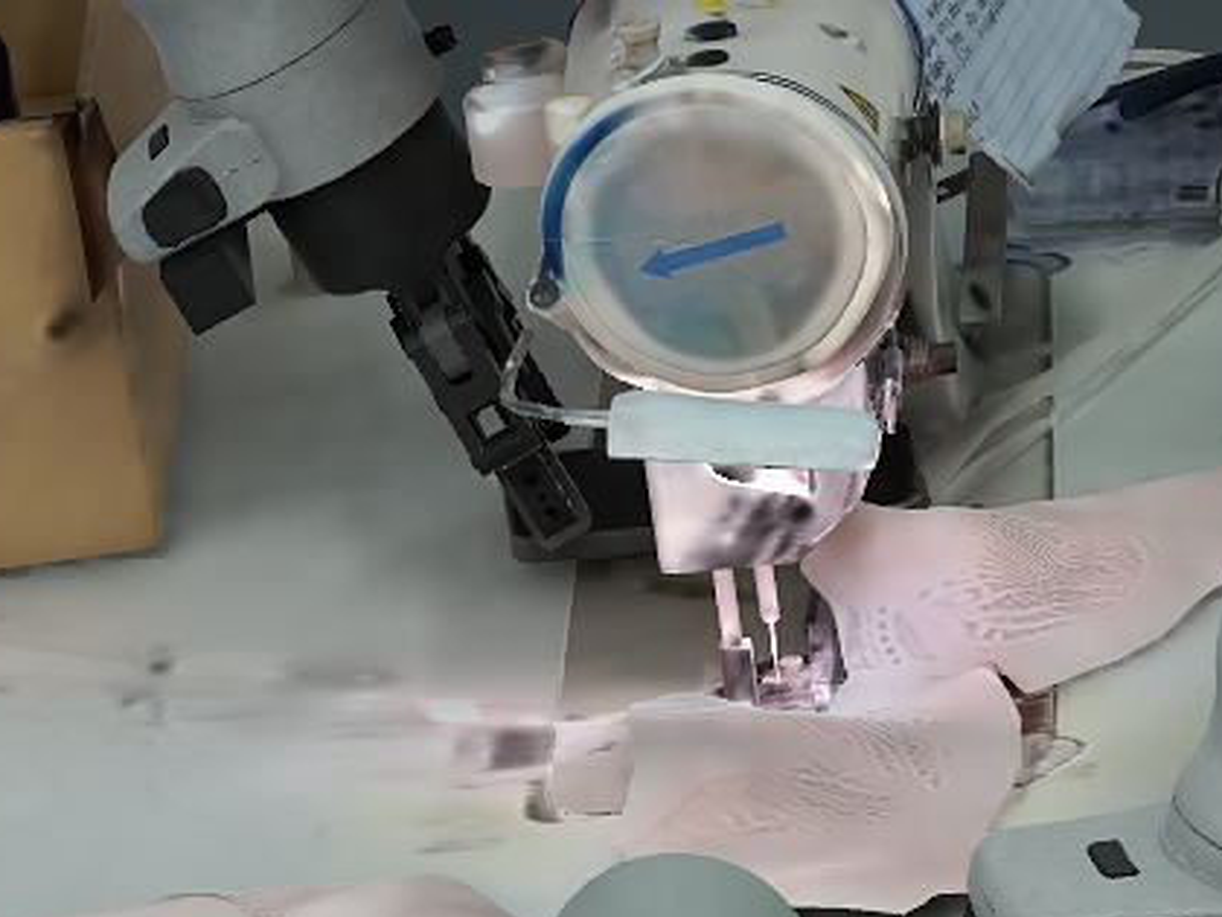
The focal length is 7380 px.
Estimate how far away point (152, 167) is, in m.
2.65
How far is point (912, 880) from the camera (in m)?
2.41
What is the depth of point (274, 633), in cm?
270.5
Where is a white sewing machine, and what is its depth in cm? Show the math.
Position in the image: (714, 292)
Opposite edges: (558, 152), (869, 308)
Size in the image = √((869 - 558)² + (308 - 152)²) = 348 px
Actual size ≈ 11.6 cm
Depth = focal length × actual size / size in the image = 7380 × 11.6 / 348 = 246.0 cm
